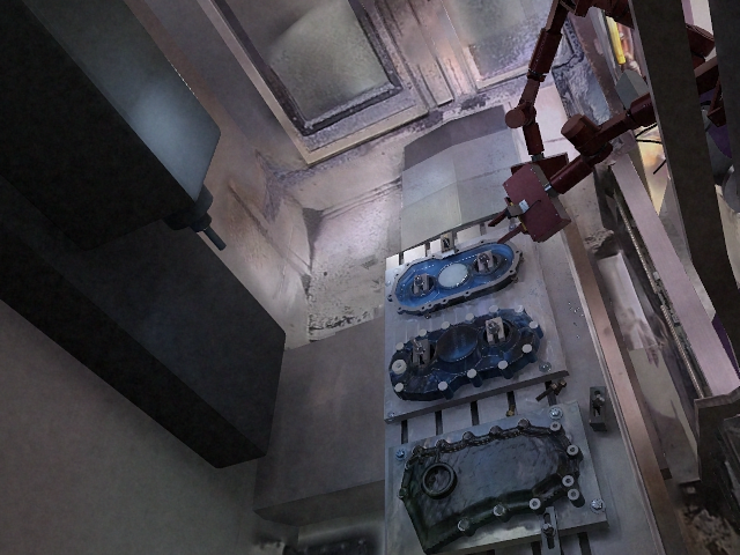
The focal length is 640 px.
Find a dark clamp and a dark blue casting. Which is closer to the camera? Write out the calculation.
Dark clamp: at (601, 423), depth: about 143.6 cm
Dark blue casting: at (451, 348), depth: about 170.9 cm
Comparison: 143.6 < 170.9
Closer to the camera: dark clamp
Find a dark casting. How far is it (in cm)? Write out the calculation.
Pixel: (518, 478)
Endpoints: (478, 436), (505, 522)
Size in pixels = sqrt((505 - 478)^2 + (522 - 436)^2) = 90 px
Physical size: about 21.2 cm
Distance = focal length * physical size / size in pixels = 640 * 21.2 / 90 = 150.8 cm
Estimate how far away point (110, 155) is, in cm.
139.1
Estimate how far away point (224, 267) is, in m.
2.158
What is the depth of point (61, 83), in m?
1.278
